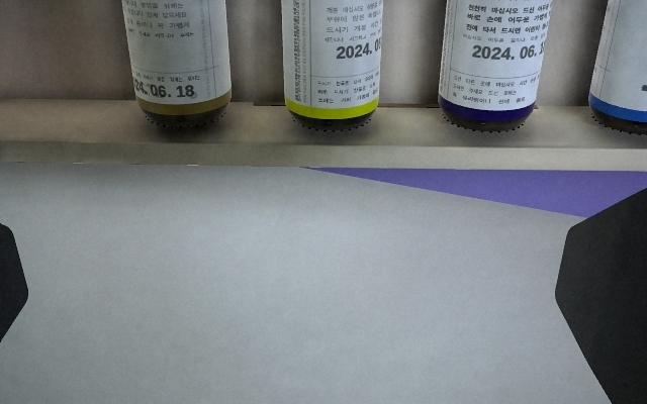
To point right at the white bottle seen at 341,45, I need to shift 1 centimetre right and 1 centimetre up.
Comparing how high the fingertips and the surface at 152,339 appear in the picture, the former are higher.
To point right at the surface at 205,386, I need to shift 4 centimetres left and 12 centimetres down.
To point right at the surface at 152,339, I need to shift 6 centimetres left and 10 centimetres down.
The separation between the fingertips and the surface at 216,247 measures 12 centimetres.
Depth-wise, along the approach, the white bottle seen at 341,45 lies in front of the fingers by 7 centimetres.
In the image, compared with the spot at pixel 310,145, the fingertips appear lower.
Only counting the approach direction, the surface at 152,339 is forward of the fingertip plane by 10 centimetres.
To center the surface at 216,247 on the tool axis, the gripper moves 3 centimetres left and 6 centimetres down.
